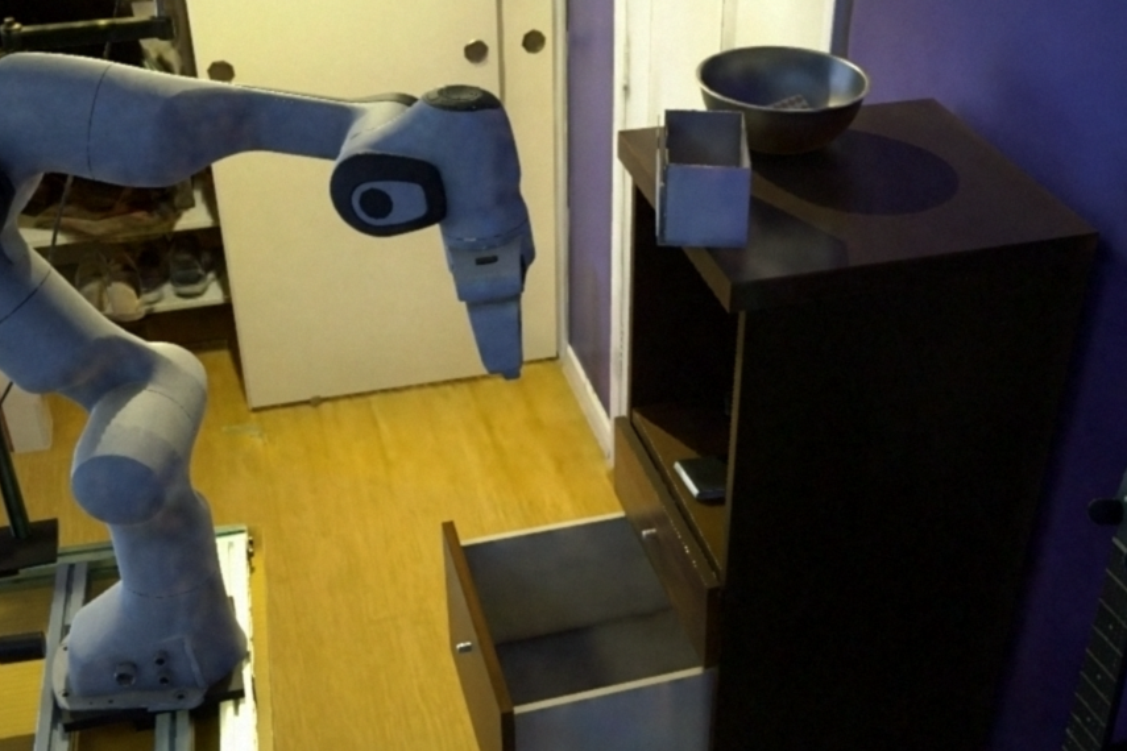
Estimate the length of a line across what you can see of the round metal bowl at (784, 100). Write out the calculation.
Real span ≈ 17.4 cm
Opposite edges: (702, 100), (863, 100)
Apparent span = 863 - 702 = 161 px
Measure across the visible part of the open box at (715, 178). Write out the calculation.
Real span ≈ 9.0 cm
Opposite edges: (656, 177), (751, 179)
Apparent span = sqrt((751 - 656)^2 + (179 - 177)^2) = 95 px
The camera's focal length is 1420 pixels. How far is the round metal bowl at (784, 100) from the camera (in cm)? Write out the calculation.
Depth = focal length * real span / apparent span = 1420 * 17.4 / 161 = 153.5 cm
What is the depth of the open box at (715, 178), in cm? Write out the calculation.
Depth = focal length * real span / apparent span = 1420 * 9.0 / 95 = 134.5 cm
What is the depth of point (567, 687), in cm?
188.8
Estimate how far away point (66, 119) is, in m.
1.272
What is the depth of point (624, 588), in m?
1.969
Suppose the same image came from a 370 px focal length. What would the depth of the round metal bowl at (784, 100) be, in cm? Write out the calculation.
Depth = focal length * real span / apparent span = 370 * 17.4 / 161 = 40.0 cm
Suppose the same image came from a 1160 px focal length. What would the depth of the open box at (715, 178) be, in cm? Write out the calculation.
Depth = focal length * real span / apparent span = 1160 * 9.0 / 95 = 109.9 cm
